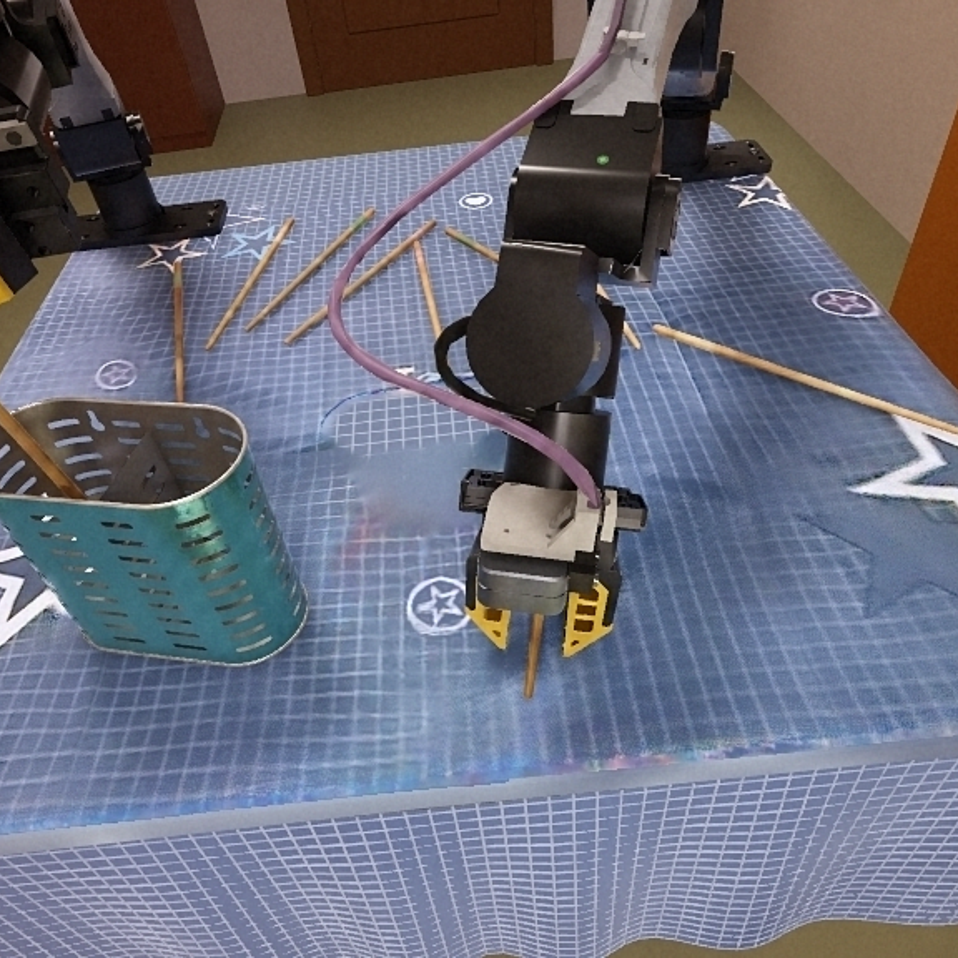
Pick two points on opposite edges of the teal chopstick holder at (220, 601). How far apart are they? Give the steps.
Physical span ≈ 16.7 cm
Edge pixels: (83, 397), (183, 661)
Apparent span = √((183 - 83)² + (661 - 397)²) = 282 px
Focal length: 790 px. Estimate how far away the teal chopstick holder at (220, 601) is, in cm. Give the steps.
Distance from the camera = focal length · physical span / apparent span = 790 · 16.7 / 282 = 46.8 cm
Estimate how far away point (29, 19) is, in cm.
45.5
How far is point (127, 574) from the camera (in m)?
0.42
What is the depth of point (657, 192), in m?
0.39
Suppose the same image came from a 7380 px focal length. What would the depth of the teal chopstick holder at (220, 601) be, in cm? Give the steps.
Distance from the camera = focal length · physical span / apparent span = 7380 · 16.7 / 282 = 437.0 cm
